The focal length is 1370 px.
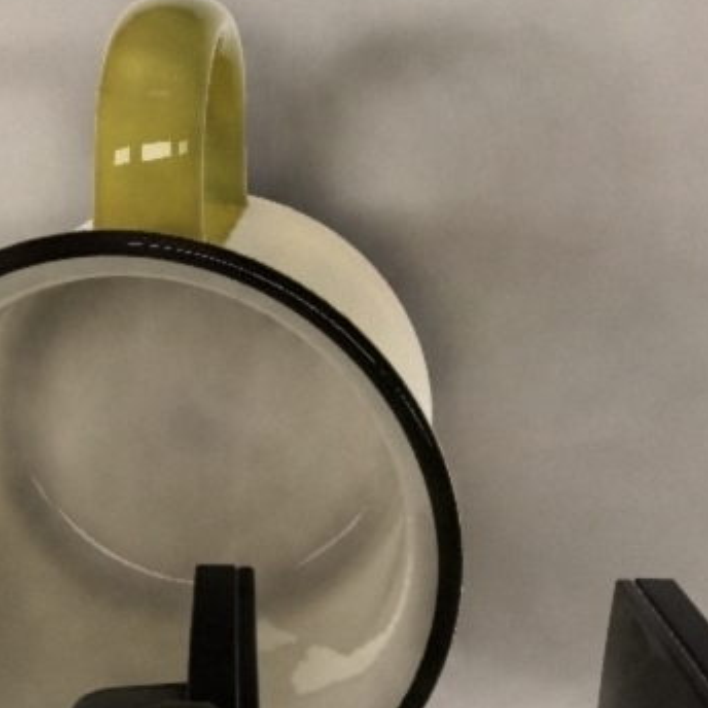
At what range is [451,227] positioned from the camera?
26.8cm

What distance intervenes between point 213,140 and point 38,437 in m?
0.073

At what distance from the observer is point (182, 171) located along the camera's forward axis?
19.2cm

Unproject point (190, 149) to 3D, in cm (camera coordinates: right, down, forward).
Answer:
(-2.3, -2.8, 19.2)

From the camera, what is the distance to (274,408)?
0.267 meters

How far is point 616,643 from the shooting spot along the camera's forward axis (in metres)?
0.161

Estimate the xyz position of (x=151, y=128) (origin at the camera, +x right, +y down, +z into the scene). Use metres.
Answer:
(-0.028, -0.031, 0.191)

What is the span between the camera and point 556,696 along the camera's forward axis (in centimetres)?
29.0

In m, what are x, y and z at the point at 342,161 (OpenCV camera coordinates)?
(-0.003, -0.036, 0.266)

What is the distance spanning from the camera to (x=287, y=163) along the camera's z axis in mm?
267

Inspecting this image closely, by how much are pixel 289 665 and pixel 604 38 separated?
0.126m

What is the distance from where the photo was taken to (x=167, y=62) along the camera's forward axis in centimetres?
19.3

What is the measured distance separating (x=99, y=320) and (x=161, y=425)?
24mm

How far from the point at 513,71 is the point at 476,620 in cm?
11.0

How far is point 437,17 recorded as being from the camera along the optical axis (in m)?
0.259

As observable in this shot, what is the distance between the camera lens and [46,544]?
0.270 m
